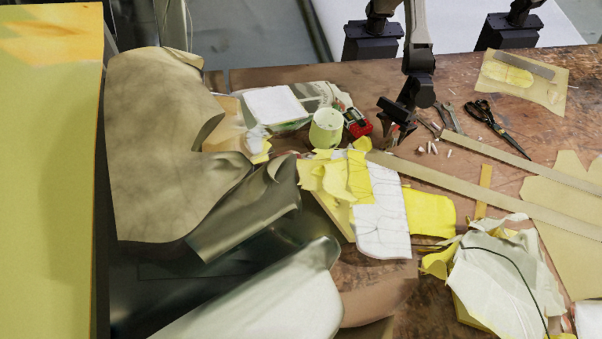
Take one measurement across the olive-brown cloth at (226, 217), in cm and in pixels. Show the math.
True span ≈ 33.2 cm
Opposite edges: (183, 240), (296, 181)
Span in the image = sqrt((296 - 183)^2 + (240 - 181)^2) = 127 px
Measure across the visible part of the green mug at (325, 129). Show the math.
True span ≈ 11.8 cm
Opposite edges: (323, 149), (329, 107)
Span in the image = sqrt((329 - 323)^2 + (149 - 107)^2) = 42 px
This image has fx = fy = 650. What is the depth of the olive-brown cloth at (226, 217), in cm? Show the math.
Depth = focal length * true span / span in the image = 650 * 33.2 / 127 = 169.9 cm
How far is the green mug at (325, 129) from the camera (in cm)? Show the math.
Depth = focal length * true span / span in the image = 650 * 11.8 / 42 = 182.6 cm
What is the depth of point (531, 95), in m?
2.051
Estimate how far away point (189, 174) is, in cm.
160.8
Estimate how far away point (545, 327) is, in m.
1.388
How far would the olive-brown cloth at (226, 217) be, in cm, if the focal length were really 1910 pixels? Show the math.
Depth = focal length * true span / span in the image = 1910 * 33.2 / 127 = 499.3 cm
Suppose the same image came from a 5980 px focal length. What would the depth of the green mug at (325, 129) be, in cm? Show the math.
Depth = focal length * true span / span in the image = 5980 * 11.8 / 42 = 1680.1 cm
